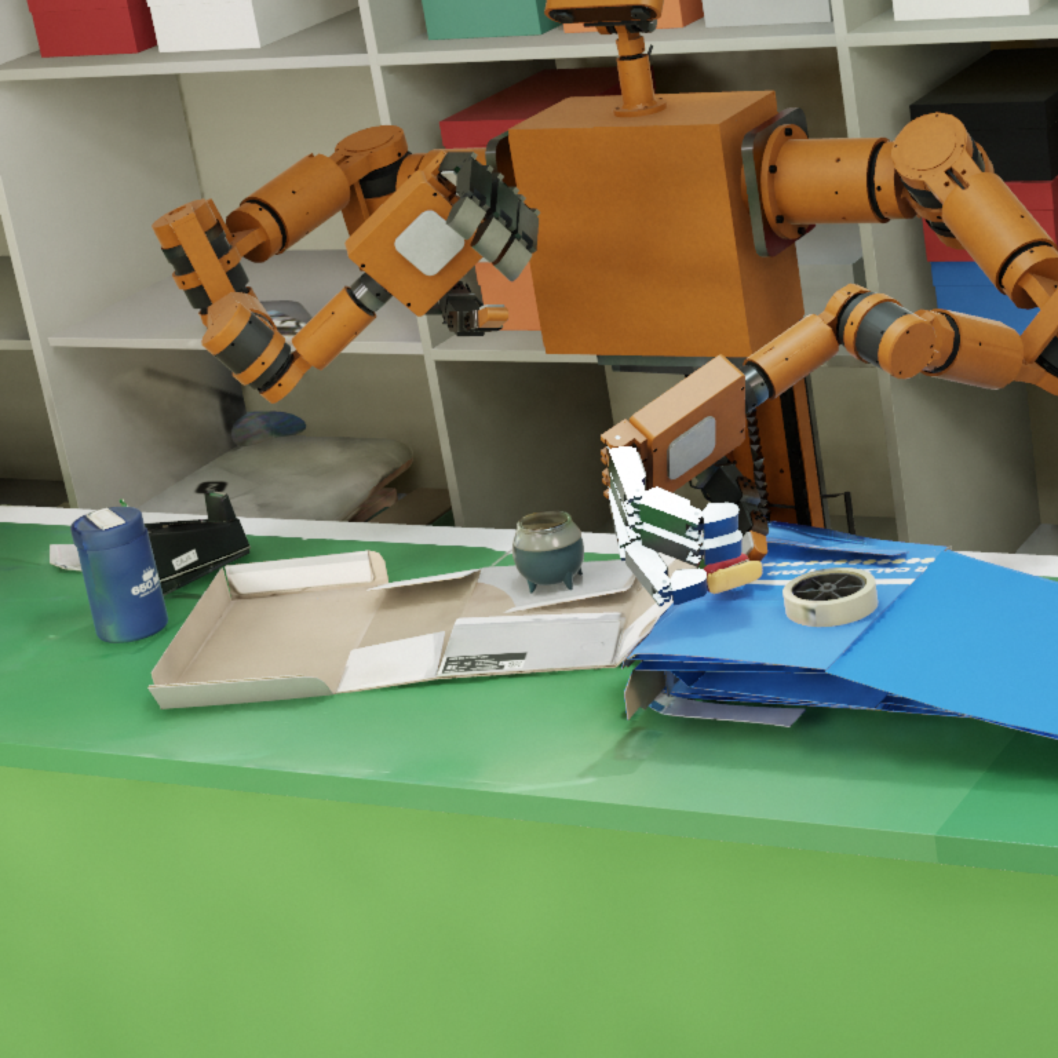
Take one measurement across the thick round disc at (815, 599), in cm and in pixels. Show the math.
Real size ≈ 9.1 cm
Edge pixels: (783, 604), (875, 591)
Size in the image = √((875 − 783)² + (604 − 591)²) = 93 px
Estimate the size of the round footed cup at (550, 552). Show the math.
Real size ≈ 8.1 cm
Edge pixels: (512, 552), (583, 552)
Size in the image = 583 − 512 = 71 px
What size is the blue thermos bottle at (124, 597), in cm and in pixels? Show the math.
Real size ≈ 11.6 cm
Edge pixels: (113, 547), (135, 640)
Size in the image = √((135 − 113)² + (640 − 547)²) = 96 px
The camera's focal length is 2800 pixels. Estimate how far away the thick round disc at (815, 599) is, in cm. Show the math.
Depth = focal length × real size / size in the image = 2800 × 9.1 / 93 = 274.0 cm
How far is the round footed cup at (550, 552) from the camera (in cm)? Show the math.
Depth = focal length × real size / size in the image = 2800 × 8.1 / 71 = 319.4 cm
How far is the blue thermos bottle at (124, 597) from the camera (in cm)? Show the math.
Depth = focal length × real size / size in the image = 2800 × 11.6 / 96 = 338.3 cm
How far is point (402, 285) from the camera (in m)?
3.169
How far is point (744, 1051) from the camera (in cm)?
275.1
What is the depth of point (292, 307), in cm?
446.5
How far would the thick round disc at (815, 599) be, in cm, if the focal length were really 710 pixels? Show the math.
Depth = focal length × real size / size in the image = 710 × 9.1 / 93 = 69.5 cm
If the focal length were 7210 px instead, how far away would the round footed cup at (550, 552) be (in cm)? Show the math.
Depth = focal length × real size / size in the image = 7210 × 8.1 / 71 = 822.5 cm
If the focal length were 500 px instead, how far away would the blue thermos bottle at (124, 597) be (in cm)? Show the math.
Depth = focal length × real size / size in the image = 500 × 11.6 / 96 = 60.4 cm
